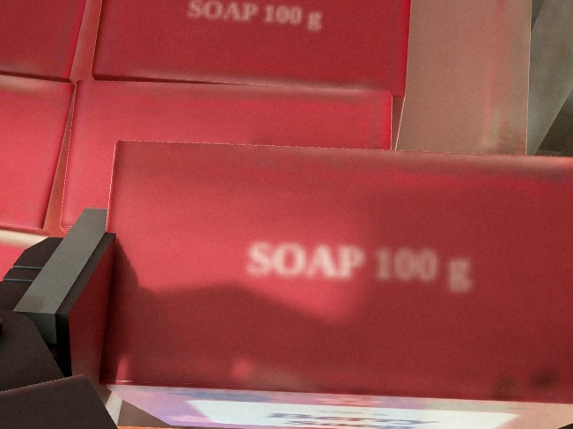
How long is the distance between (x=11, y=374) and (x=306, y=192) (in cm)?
5.3

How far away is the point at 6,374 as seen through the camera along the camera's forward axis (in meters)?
0.103

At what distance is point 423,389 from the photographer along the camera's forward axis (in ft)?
0.435

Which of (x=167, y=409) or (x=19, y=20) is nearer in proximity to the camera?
(x=167, y=409)

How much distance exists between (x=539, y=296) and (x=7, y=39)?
0.147m

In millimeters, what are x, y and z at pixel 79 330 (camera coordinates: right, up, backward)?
(-25, -14, -124)

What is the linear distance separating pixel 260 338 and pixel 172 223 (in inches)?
0.81

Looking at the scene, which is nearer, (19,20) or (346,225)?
(346,225)

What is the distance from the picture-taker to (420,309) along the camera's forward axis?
136 millimetres

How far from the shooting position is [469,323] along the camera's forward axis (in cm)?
13.5

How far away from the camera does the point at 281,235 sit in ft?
0.458

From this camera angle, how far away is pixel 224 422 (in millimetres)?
186

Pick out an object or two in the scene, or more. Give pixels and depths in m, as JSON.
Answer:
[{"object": "red carton", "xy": [390, 315], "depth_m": 0.136}]

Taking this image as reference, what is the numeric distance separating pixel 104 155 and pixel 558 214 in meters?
0.116

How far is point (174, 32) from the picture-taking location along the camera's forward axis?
23.1 centimetres

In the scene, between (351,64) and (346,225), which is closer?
(346,225)

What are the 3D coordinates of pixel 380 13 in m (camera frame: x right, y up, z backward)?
(0.022, 0.046, -0.230)

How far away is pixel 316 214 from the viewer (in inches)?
5.52
